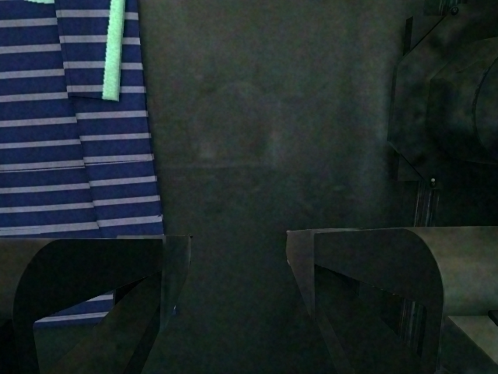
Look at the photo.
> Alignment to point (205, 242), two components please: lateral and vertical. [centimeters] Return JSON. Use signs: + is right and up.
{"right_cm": -5.5, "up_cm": -12.9}
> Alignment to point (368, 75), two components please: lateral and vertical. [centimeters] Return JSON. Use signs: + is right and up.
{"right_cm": 14.8, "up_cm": 8.5}
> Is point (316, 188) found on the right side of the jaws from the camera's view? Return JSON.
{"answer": true}
